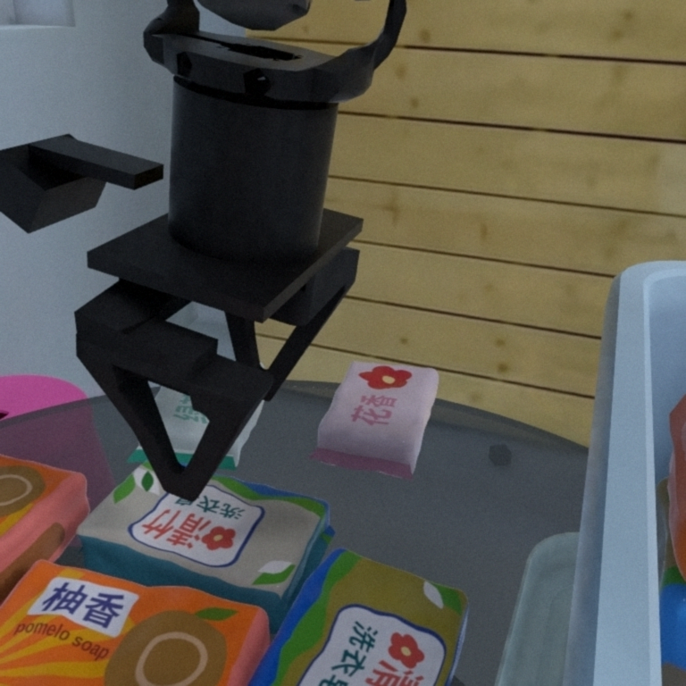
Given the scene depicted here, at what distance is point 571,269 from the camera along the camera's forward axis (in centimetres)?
105.5

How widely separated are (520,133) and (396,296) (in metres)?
0.32

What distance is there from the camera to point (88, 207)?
30.1 centimetres

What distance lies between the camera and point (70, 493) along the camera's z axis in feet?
1.13

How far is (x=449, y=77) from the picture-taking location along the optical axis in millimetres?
1007

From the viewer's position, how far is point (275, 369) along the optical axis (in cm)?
33.4

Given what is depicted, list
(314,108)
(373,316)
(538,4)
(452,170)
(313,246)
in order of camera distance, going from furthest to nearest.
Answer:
(373,316)
(452,170)
(538,4)
(313,246)
(314,108)

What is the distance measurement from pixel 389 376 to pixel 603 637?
36.7cm

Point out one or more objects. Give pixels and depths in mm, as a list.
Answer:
- pink soap packet (379, 405): 431 mm

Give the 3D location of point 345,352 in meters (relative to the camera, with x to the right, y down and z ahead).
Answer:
(0.004, 0.017, 1.213)

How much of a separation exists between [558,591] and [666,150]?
819 mm

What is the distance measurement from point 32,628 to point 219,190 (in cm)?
18.3

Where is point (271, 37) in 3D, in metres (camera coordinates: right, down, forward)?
(-0.111, -0.472, 1.059)

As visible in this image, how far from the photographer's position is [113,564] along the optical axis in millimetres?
322

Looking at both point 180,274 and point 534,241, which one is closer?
point 180,274

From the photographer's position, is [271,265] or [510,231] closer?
[271,265]

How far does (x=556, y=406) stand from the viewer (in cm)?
114.0

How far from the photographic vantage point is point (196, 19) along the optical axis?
0.802ft
